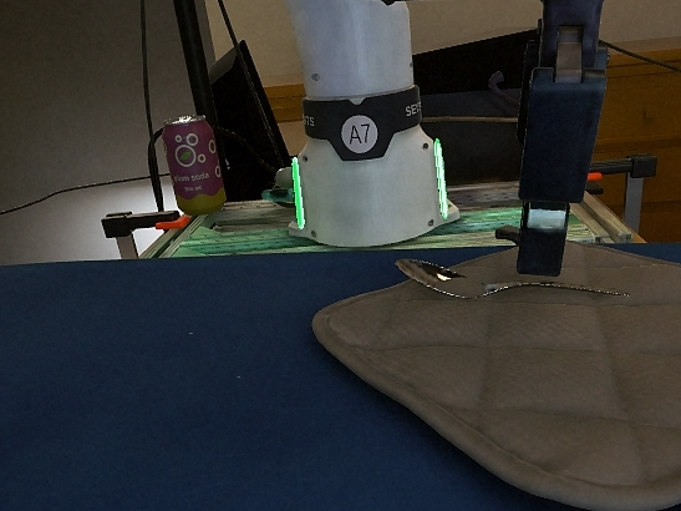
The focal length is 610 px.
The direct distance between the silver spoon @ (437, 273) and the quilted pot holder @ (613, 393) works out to 5.5 in.
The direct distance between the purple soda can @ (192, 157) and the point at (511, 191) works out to 15.6 in.
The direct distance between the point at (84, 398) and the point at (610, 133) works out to 81.6 in.
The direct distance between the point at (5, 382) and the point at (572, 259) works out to 12.7 in.
